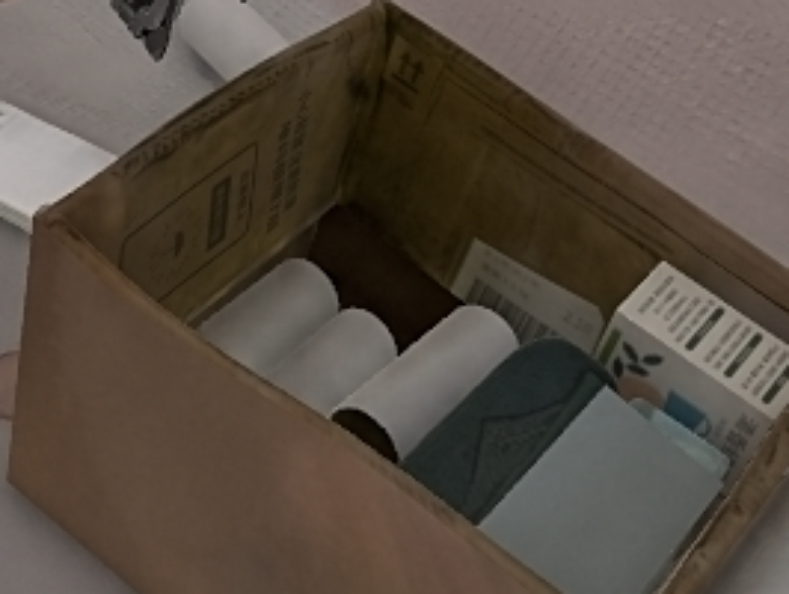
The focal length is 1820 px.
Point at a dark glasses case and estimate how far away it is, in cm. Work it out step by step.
Position in the image: (473, 458)
Endpoints: (474, 388), (539, 458)
Apparent size = √((539 − 474)² + (458 − 388)²) = 96 px
Physical size ≈ 4.4 cm
Distance from the camera = focal length × physical size / apparent size = 1820 × 4.4 / 96 = 83.4 cm
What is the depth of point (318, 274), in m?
0.970
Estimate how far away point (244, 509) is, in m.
0.774
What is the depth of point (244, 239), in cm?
90.5
